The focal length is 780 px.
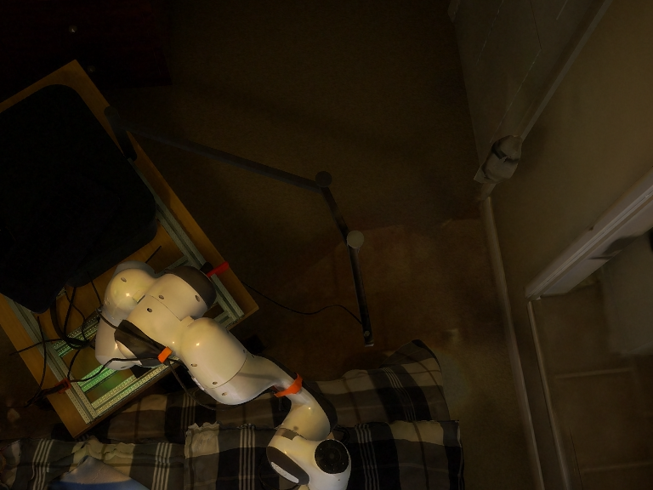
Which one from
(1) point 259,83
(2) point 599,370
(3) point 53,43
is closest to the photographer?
(2) point 599,370

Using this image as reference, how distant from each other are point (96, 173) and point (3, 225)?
356mm

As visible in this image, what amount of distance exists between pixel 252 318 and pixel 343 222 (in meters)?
1.047

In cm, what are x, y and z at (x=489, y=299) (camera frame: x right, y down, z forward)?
(63.2, 21.3, 301.1)

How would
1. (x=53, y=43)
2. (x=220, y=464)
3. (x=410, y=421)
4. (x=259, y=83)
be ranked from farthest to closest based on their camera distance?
(x=259, y=83)
(x=53, y=43)
(x=410, y=421)
(x=220, y=464)

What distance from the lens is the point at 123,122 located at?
6.889 ft

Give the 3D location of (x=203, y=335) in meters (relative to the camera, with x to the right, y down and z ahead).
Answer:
(-0.226, 0.167, 1.428)

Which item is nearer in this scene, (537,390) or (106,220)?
(106,220)

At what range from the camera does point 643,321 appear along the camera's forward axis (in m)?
2.451

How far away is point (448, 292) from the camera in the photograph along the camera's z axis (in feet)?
9.887

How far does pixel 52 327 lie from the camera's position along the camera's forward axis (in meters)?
2.158

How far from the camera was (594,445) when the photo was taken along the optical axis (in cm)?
248.2

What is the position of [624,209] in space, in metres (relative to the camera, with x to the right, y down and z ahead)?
(0.726, -0.086, 1.890)

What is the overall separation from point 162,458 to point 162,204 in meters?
0.708

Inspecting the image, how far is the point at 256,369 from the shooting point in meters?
1.499

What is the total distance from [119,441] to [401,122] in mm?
1770

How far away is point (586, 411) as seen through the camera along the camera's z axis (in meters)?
2.516

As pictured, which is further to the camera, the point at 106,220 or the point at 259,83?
the point at 259,83

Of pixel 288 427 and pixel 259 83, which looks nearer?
pixel 288 427

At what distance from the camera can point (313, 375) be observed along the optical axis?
2888mm

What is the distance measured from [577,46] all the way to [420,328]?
1260 millimetres

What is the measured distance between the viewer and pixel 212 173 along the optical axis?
10.274ft

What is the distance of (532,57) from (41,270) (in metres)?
1.604
